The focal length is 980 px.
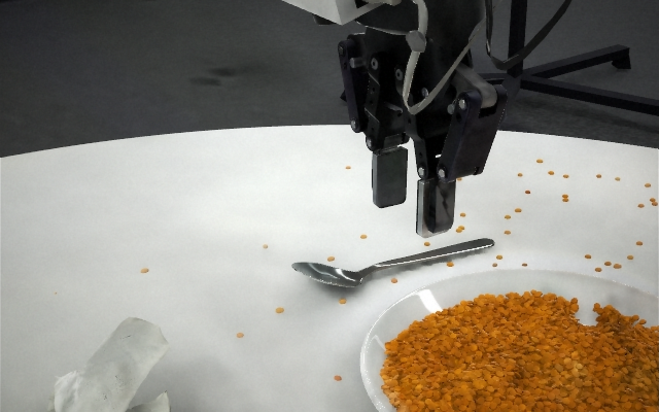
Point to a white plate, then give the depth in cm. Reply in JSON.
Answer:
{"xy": [556, 279], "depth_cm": 57.4}

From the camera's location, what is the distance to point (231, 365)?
53.0 cm

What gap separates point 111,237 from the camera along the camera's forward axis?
664 millimetres

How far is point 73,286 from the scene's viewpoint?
0.605 meters

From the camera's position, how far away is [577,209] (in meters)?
0.696

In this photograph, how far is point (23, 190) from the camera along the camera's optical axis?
733 mm

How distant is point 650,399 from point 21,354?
33.4 centimetres

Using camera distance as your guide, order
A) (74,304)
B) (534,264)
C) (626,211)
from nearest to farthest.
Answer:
(74,304) → (534,264) → (626,211)

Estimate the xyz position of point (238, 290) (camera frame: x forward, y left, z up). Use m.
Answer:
(0.599, 0.056, -0.052)

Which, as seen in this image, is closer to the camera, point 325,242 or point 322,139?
point 325,242

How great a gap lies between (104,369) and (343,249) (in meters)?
0.238

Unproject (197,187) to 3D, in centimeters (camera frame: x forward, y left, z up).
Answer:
(73.4, 9.9, 1.4)

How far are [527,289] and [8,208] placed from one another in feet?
1.230

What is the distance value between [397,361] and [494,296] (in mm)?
90

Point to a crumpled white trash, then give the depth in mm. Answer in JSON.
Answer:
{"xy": [144, 338], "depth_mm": 452}

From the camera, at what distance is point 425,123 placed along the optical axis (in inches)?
22.01

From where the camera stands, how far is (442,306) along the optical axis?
1.832ft

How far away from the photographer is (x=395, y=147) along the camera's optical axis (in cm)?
61.2
